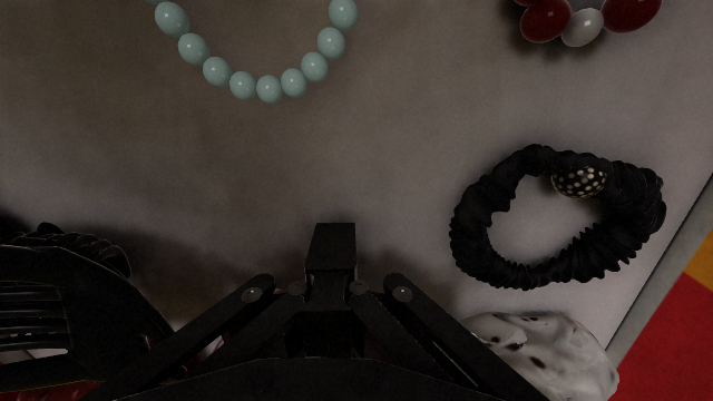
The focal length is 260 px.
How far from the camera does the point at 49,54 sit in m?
0.063

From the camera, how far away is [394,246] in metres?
0.092

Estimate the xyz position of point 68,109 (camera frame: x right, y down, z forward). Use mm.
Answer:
(-76, -24, 69)

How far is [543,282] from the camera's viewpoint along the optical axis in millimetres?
90

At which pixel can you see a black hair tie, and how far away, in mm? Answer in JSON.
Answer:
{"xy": [638, 206], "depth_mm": 66}

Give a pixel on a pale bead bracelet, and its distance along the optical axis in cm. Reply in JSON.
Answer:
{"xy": [217, 68], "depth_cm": 5.9}

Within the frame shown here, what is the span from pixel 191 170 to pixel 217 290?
0.050 meters

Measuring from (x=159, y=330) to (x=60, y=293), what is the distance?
1.21 inches

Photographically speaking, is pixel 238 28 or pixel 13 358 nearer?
pixel 238 28

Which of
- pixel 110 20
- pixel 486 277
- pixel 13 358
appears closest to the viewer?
pixel 110 20

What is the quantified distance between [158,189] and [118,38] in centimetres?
4.0

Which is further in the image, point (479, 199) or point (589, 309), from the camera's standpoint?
point (589, 309)

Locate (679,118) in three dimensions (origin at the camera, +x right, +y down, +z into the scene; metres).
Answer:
(0.088, -0.022, 0.071)

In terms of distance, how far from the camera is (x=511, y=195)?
0.073 metres

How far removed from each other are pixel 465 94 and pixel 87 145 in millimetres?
105

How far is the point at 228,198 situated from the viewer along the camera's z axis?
8.2 cm

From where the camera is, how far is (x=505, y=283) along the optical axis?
9.1 centimetres

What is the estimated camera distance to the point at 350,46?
0.063m

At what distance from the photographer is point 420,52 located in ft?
0.209
